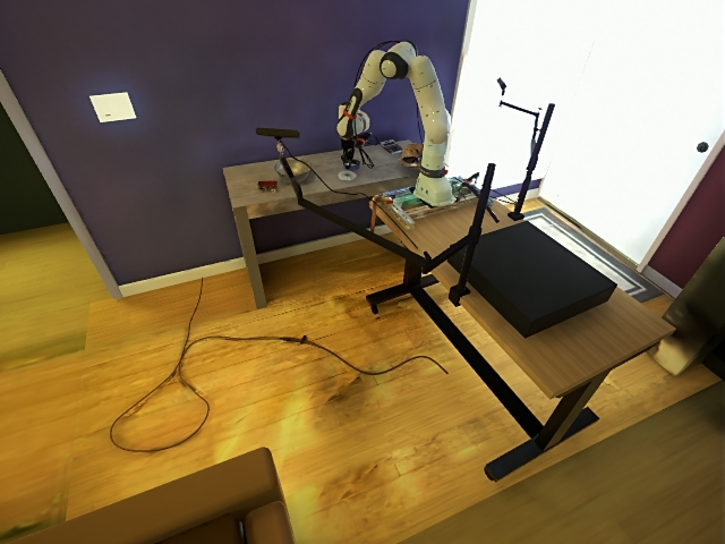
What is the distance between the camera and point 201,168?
227.1 centimetres

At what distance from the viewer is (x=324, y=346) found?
7.594 feet

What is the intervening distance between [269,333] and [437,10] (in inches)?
81.65

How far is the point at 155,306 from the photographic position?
8.273 ft

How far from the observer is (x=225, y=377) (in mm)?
2147

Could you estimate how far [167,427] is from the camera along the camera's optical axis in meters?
1.935

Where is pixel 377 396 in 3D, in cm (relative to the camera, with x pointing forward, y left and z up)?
(208.2, -8.0, -64.5)

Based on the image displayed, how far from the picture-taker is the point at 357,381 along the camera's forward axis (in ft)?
7.037

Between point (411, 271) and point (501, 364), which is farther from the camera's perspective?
point (411, 271)

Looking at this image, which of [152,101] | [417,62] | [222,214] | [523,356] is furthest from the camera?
[222,214]

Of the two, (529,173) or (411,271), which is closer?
(529,173)

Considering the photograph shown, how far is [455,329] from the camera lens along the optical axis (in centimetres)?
226.6

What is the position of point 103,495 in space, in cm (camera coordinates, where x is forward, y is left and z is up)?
(170.7, 110.4, -95.4)

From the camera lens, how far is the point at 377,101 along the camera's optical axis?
2.435 m

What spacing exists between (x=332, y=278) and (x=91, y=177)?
1475 mm

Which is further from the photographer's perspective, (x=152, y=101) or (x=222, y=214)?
(x=222, y=214)

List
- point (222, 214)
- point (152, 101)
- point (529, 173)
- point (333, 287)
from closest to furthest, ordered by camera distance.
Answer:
point (529, 173) < point (152, 101) < point (222, 214) < point (333, 287)

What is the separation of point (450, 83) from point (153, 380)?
8.123 ft

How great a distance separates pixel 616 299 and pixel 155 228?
2397 millimetres

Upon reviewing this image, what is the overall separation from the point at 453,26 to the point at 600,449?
7.816 ft

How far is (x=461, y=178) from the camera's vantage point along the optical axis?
2.153 m

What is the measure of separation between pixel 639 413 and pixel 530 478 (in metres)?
0.732

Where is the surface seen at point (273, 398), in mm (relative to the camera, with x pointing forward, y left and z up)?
(2062, 458, -651)
